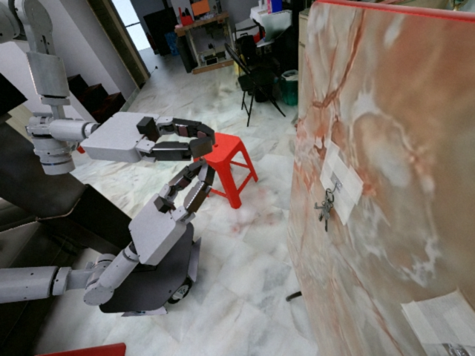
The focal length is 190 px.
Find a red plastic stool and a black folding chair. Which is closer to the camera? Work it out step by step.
Red plastic stool: at (223, 155), depth ≈ 119.6 cm
Black folding chair: at (267, 73), depth ≈ 201.9 cm
Comparison: 119.6 < 201.9
Closer to the camera: red plastic stool
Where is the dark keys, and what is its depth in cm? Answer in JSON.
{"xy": [326, 207], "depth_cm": 32.5}
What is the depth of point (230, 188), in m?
1.302
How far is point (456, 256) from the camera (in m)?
0.150
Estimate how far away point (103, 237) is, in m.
0.729
